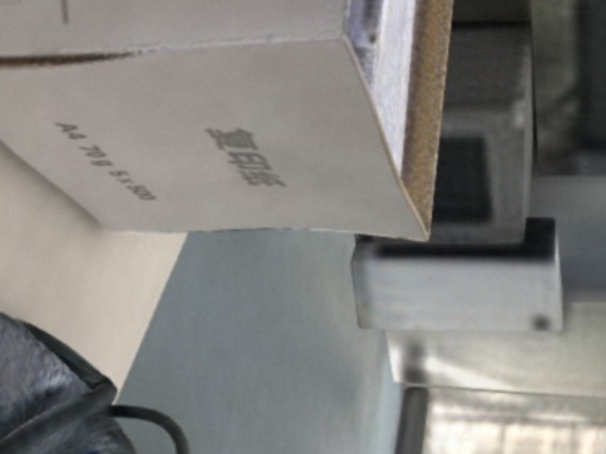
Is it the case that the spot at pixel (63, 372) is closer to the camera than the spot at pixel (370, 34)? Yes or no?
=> No
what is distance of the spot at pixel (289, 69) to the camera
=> 55.1 cm
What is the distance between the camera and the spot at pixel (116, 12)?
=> 55.9 cm
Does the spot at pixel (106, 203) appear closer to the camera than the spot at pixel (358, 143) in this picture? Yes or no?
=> No
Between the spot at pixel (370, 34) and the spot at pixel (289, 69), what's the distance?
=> 4.2 cm
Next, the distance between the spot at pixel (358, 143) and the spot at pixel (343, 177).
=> 4.5 cm
